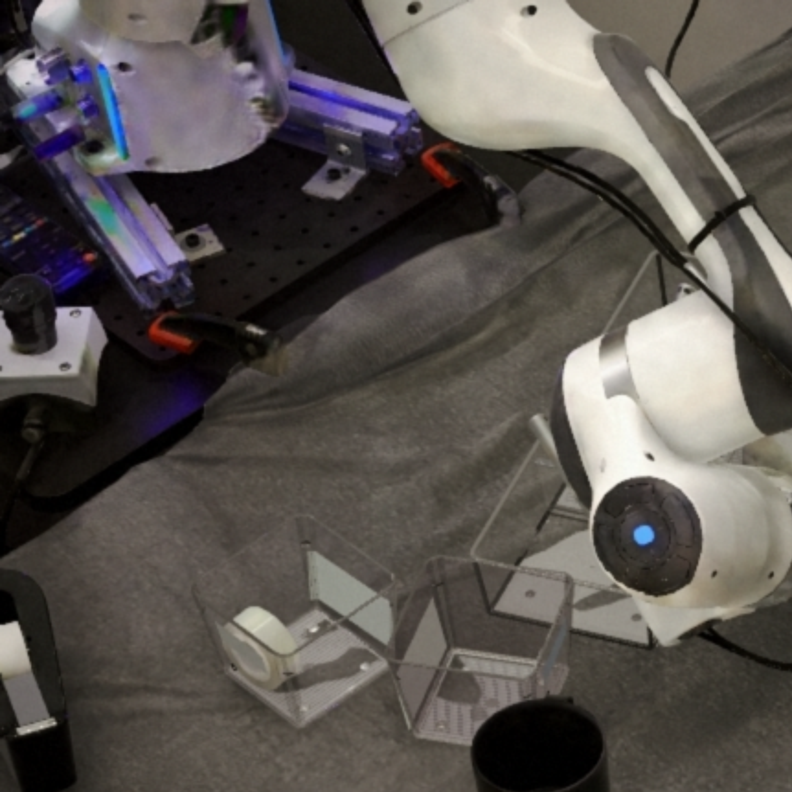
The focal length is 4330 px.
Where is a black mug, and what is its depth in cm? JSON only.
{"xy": [524, 745], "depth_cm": 266.0}
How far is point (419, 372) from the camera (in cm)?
303.7
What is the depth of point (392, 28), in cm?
257.5
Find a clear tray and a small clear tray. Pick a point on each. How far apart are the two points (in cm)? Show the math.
Clear tray: pixel (324, 598), depth ~ 284.7 cm
Small clear tray: pixel (486, 651), depth ~ 281.5 cm
Difference across the image ~ 11.3 cm
Depth difference = 284.7 - 281.5 = 3.2 cm
Total distance = sqrt(difference across the image**2 + depth difference**2) = sqrt(11.3**2 + 3.2**2) = 11.7 cm
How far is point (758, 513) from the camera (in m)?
2.587
